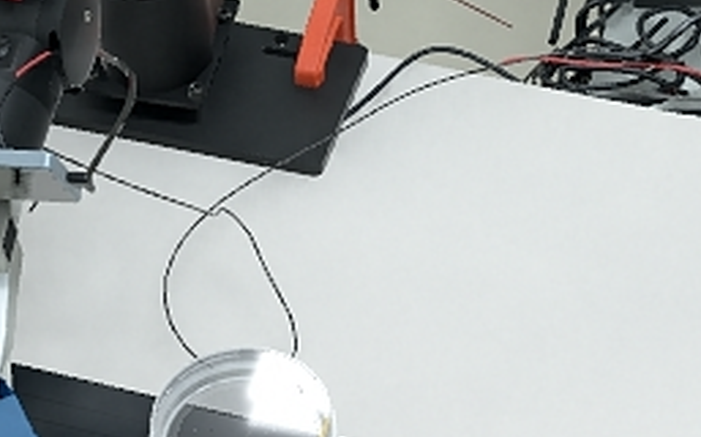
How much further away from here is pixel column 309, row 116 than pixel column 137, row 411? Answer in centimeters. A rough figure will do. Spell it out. Thirty-three centimetres
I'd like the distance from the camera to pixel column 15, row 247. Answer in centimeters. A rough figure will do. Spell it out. One hundred thirty-four centimetres
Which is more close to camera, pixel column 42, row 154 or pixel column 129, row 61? Pixel column 42, row 154
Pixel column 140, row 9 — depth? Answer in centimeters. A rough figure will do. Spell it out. One hundred sixty centimetres
